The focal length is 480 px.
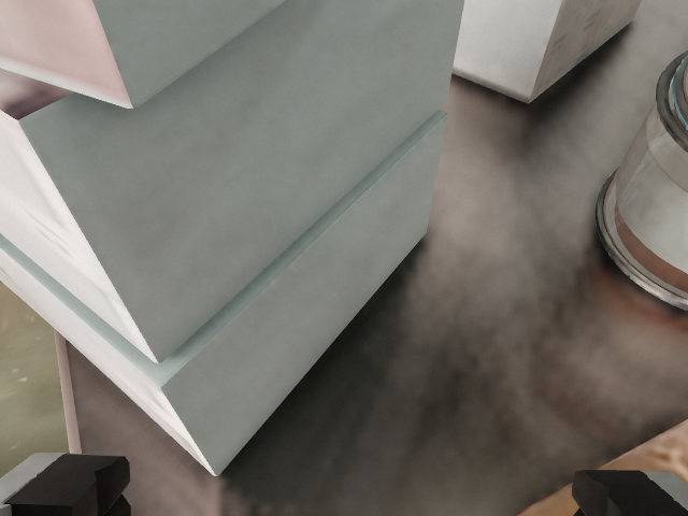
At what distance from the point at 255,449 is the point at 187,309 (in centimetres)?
7.7

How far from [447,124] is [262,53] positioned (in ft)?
0.717

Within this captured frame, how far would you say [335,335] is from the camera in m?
0.190

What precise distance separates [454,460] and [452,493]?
1.1 centimetres

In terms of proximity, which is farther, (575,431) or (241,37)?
(575,431)

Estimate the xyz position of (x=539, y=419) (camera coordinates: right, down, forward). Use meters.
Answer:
(0.069, 0.057, 0.171)

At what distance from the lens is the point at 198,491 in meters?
0.156

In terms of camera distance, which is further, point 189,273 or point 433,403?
point 433,403

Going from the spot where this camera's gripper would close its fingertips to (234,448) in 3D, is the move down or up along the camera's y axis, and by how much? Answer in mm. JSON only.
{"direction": "down", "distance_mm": 20}

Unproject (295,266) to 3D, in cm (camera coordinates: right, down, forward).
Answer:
(-1.4, 0.2, 13.5)

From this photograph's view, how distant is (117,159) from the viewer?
0.077 meters

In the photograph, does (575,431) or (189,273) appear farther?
(575,431)

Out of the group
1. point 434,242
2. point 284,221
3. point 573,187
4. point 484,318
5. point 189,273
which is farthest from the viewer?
point 573,187

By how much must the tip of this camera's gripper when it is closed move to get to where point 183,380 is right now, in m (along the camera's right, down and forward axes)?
(-0.039, -0.013, 0.029)

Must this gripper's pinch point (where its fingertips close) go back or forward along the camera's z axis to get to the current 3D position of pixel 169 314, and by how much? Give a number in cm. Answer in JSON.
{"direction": "forward", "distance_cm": 2.0}

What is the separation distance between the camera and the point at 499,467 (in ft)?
0.527

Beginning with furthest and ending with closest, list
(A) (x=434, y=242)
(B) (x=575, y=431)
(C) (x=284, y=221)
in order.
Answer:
(A) (x=434, y=242) > (B) (x=575, y=431) > (C) (x=284, y=221)

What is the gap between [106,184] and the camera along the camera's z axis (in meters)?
0.078

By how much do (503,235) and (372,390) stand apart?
0.103 meters

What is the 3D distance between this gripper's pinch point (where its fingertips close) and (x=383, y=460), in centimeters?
8.2

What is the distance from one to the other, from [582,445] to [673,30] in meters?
0.364

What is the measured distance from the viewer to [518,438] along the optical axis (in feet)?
0.548

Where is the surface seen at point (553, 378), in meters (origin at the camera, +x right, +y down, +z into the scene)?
(0.078, 0.045, 0.182)

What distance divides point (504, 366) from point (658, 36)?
1.090 ft

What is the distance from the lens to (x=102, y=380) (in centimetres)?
18.2

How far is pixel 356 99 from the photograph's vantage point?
128 mm

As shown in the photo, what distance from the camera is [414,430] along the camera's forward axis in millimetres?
169
